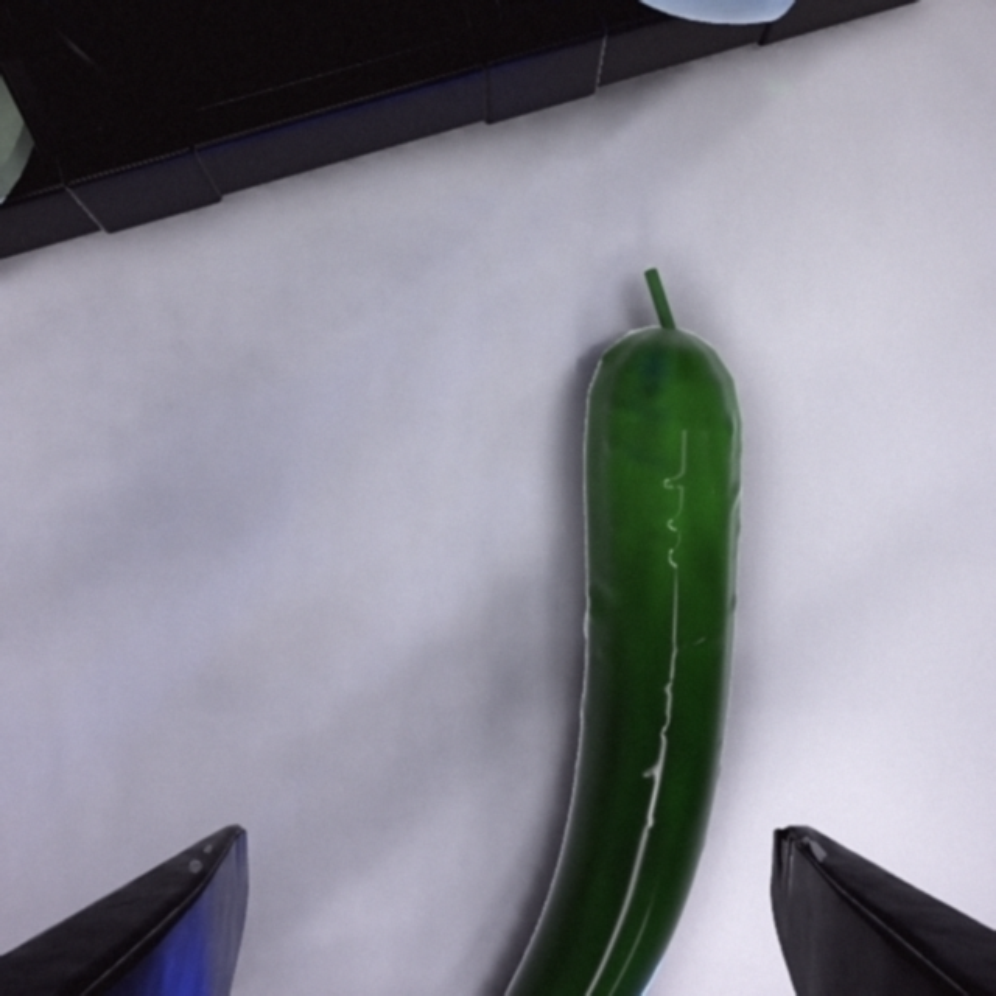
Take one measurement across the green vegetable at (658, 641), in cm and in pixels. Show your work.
True size ≈ 2.6 cm
Edge pixels: (585, 632), (732, 652)
Size in the image = √((732 - 585)² + (652 - 632)²) = 148 px
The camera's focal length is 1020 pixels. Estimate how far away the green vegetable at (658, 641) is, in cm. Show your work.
Distance from the camera = focal length · true size / size in the image = 1020 · 2.6 / 148 = 17.9 cm
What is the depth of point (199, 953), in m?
0.09
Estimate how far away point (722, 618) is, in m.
0.18
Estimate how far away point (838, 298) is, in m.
0.22
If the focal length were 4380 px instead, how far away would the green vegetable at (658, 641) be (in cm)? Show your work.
Distance from the camera = focal length · true size / size in the image = 4380 · 2.6 / 148 = 76.9 cm
